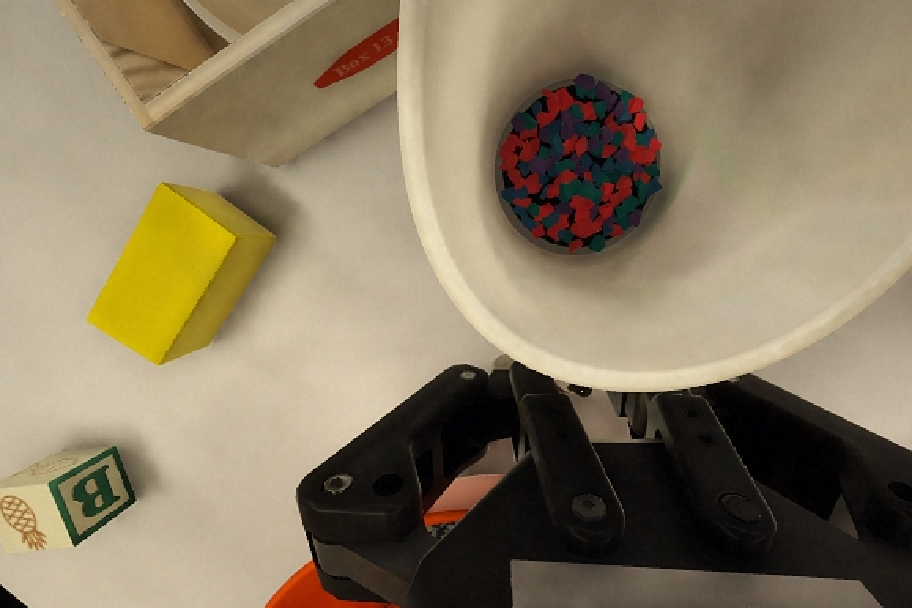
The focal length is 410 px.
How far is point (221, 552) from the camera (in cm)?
20.4
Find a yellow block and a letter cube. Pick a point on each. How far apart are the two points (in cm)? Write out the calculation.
Yellow block: pixel (189, 296), depth ≈ 14.5 cm
Letter cube: pixel (38, 500), depth ≈ 16.3 cm
Difference in the image plane ≈ 10.8 cm
Depth difference = 16.3 - 14.5 = 1.8 cm
Distance = √(difference in the image plane² + depth difference²) = √(10.8² + 1.8²) = 10.9 cm
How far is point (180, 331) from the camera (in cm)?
14.9
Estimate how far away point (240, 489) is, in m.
0.20
